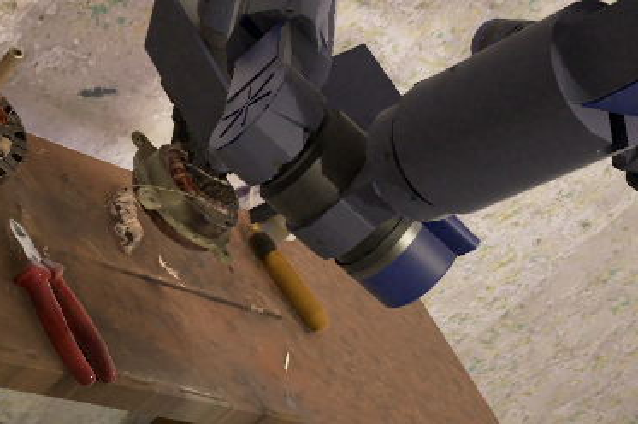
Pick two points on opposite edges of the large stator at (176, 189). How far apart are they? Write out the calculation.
Actual size ≈ 9.6 cm
Edges: (131, 172), (237, 213)
Size in the image = √((237 − 131)² + (213 − 172)²) = 114 px
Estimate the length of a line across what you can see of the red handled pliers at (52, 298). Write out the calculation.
Actual size ≈ 17.0 cm
Edges: (5, 220), (105, 384)
Size in the image = √((105 − 5)² + (384 − 220)²) = 192 px
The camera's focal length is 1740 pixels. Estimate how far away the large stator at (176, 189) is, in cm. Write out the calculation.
Depth = focal length × actual size ÷ size in the image = 1740 × 9.6 ÷ 114 = 146.5 cm
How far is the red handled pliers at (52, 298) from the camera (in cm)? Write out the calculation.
Depth = focal length × actual size ÷ size in the image = 1740 × 17.0 ÷ 192 = 154.1 cm
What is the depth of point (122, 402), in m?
1.56
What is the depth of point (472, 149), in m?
0.84
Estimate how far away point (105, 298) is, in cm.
162.7
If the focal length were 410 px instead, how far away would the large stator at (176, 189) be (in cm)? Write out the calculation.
Depth = focal length × actual size ÷ size in the image = 410 × 9.6 ÷ 114 = 34.5 cm
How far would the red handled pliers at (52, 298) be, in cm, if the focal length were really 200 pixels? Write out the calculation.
Depth = focal length × actual size ÷ size in the image = 200 × 17.0 ÷ 192 = 17.7 cm
